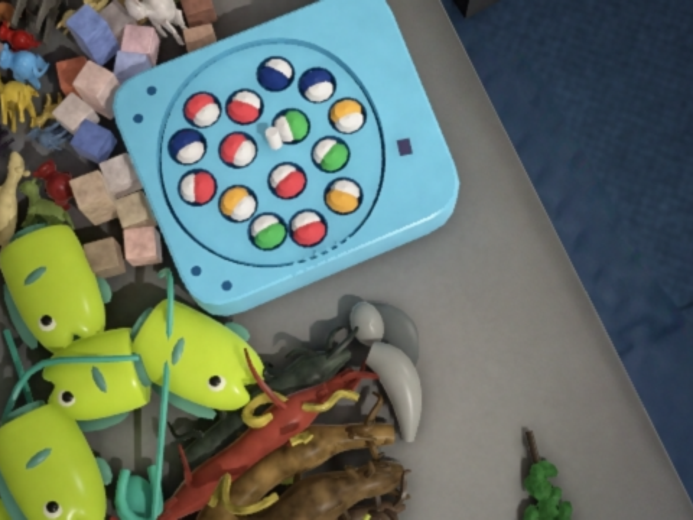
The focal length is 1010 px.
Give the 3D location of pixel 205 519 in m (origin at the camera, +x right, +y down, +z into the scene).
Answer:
(-0.081, 0.149, 0.584)

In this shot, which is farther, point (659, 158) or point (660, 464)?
point (659, 158)

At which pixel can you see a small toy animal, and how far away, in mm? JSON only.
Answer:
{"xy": [35, 211], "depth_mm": 636}

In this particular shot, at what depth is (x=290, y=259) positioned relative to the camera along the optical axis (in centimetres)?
60.6

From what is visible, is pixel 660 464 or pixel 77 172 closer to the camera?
pixel 660 464

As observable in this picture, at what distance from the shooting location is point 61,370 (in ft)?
1.939

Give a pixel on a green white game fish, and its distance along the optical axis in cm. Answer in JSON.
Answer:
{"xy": [325, 149], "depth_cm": 61.7}

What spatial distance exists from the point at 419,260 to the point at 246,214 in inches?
4.44

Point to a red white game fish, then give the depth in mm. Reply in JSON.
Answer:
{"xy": [303, 230], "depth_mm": 605}

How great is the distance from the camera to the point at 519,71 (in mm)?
1129

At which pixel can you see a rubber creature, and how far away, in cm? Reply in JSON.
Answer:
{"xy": [256, 487], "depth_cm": 58.4}

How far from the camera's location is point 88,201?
1.993 feet

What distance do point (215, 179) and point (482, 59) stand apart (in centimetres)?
59.1

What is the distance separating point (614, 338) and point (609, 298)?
1.70 inches

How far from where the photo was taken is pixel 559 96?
1122 mm

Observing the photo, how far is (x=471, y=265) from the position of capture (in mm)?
636

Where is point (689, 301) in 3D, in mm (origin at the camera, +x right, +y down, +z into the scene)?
(362, 43, 1065)

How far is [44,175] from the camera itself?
62.6 cm

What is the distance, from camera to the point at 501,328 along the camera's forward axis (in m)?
0.626

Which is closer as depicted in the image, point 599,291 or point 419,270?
point 419,270

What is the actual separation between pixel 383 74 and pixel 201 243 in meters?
0.153
